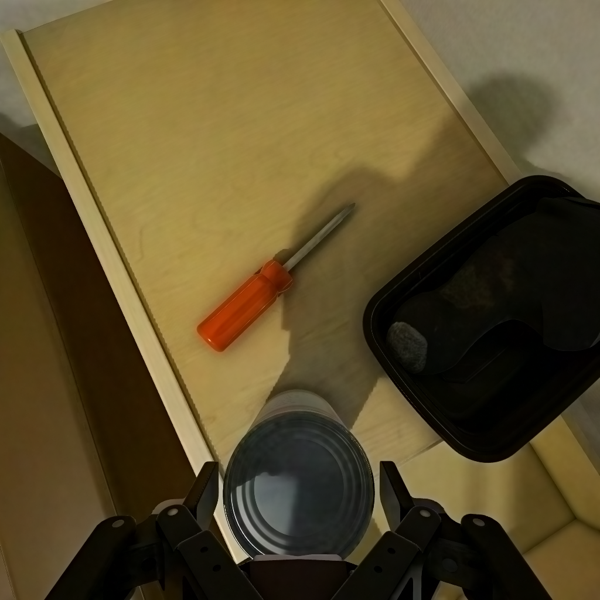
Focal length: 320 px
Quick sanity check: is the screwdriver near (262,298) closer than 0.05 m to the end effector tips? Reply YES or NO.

NO

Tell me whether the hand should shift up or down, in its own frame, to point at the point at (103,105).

up

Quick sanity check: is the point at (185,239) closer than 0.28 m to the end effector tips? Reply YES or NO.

YES

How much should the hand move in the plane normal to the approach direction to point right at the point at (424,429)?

right 0.106 m, down 0.016 m

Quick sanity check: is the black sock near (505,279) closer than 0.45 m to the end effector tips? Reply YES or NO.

YES

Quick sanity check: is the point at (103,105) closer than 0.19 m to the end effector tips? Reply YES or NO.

NO

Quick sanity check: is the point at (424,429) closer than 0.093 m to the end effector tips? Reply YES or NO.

NO

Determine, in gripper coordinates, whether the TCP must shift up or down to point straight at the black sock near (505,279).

up

